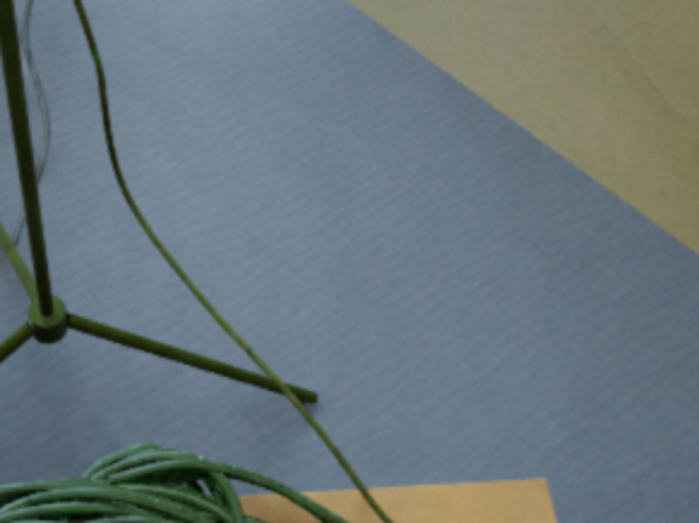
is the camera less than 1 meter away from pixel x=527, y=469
no

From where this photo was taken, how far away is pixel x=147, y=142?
approx. 1.51 meters

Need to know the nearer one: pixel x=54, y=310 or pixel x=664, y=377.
pixel x=54, y=310

